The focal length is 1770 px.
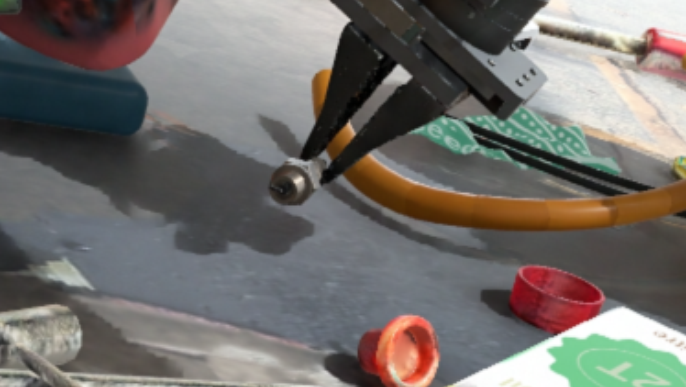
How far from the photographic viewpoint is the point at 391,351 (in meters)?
0.698

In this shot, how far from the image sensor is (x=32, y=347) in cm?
62.4

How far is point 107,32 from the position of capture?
76.2cm

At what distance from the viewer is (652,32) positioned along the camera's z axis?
1.475m

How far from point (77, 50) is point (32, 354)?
19.6 centimetres

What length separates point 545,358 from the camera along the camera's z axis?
631 mm

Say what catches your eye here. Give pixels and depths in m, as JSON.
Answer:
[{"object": "orange hose", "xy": [620, 213], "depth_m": 0.891}, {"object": "small red plastic cap", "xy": [417, 347], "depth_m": 0.719}]

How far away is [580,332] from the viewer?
0.666m

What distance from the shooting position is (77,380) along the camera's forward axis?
1.999 ft

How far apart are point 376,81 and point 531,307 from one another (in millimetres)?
127

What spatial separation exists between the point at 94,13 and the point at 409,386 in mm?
208

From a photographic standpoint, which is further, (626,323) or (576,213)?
(576,213)

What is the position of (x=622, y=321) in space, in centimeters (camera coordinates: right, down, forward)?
(11.0, 5.0, 69.2)

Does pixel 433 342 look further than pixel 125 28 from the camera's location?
No

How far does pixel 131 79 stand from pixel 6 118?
6.8 cm

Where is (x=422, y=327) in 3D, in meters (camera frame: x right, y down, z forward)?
(0.032, 0.054, 0.711)

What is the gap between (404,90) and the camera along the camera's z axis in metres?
0.765

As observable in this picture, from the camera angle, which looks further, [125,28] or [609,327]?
[125,28]
